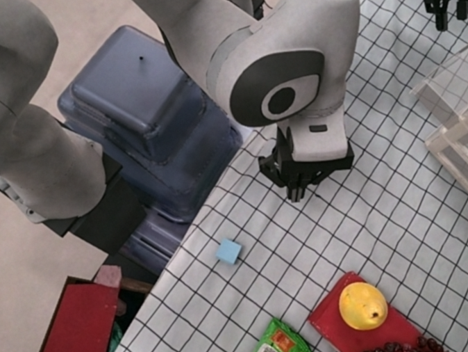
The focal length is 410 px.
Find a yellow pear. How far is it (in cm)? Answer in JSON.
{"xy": [353, 305], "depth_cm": 64.0}
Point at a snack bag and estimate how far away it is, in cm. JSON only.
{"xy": [274, 350], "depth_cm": 67.1}
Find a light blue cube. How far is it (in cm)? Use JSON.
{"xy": [230, 248], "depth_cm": 72.5}
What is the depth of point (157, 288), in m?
0.73
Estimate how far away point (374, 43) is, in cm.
92.8
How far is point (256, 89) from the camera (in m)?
0.39
